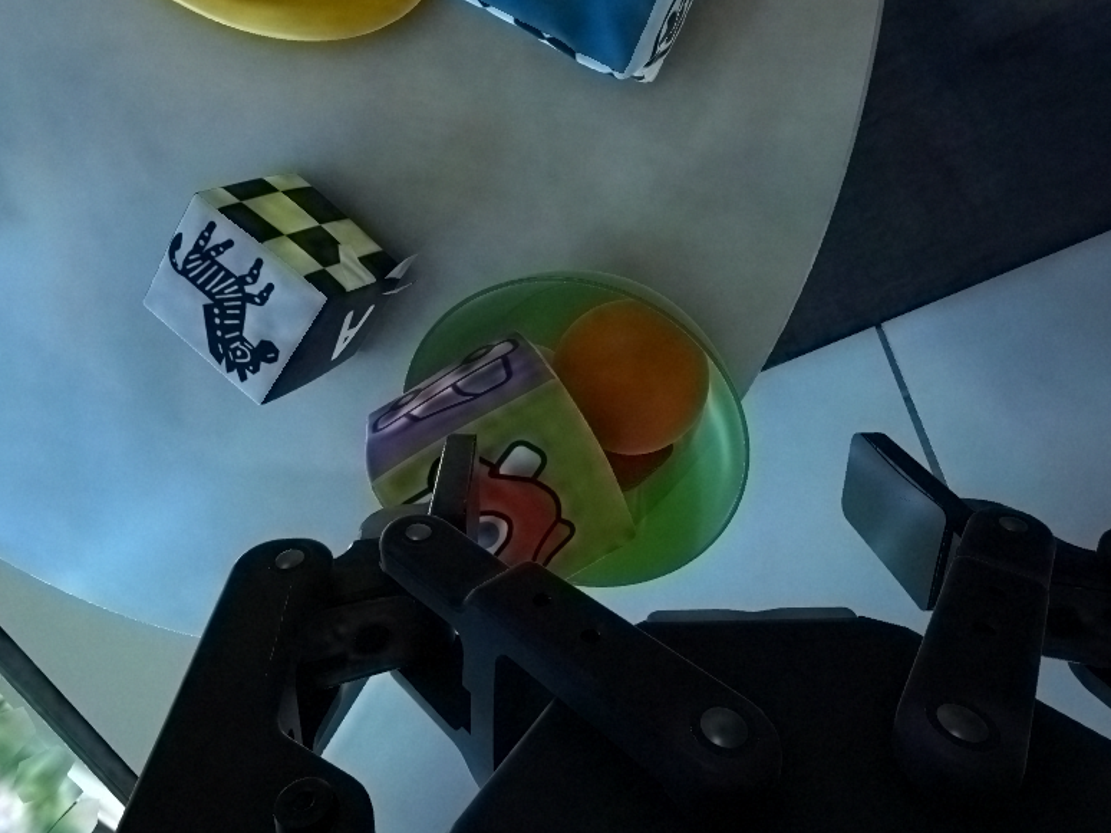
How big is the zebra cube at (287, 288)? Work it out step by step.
Physical span ≈ 10.9 cm
Edge pixels: (186, 209), (360, 345)
Span in the image = √((360 − 186)² + (345 − 209)²) = 221 px
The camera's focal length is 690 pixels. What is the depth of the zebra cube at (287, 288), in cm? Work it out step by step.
Depth = focal length × physical span ÷ span in the image = 690 × 10.9 ÷ 221 = 34.0 cm
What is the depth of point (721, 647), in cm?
9.1
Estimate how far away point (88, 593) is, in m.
0.590
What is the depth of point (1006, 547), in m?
0.111
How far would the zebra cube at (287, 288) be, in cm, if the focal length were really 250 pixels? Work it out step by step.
Depth = focal length × physical span ÷ span in the image = 250 × 10.9 ÷ 221 = 12.3 cm
